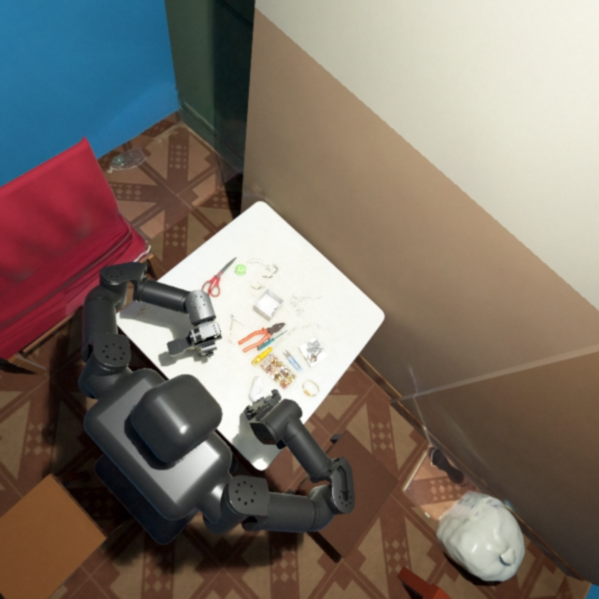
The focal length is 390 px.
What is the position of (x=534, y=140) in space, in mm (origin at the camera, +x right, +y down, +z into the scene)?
(493, -332, 811)

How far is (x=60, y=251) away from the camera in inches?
58.67

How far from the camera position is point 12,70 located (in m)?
1.635

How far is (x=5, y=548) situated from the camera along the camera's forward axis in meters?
1.377

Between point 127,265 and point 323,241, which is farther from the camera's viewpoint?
point 323,241

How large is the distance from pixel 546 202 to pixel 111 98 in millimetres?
2193

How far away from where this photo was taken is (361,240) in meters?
1.476

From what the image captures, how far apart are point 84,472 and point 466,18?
2.202 meters

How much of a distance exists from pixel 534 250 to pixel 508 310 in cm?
25.2

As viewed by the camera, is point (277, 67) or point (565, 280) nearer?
point (565, 280)

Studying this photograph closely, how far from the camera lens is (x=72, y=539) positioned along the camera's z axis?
55.94 inches

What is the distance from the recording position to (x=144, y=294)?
47.02 inches

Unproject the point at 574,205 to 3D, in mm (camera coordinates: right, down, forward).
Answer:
(595, -204, 839)

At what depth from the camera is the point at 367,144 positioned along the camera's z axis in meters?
1.148

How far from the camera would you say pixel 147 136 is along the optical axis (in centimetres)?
251.6

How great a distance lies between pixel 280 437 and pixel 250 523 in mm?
220

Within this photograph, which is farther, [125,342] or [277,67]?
[277,67]
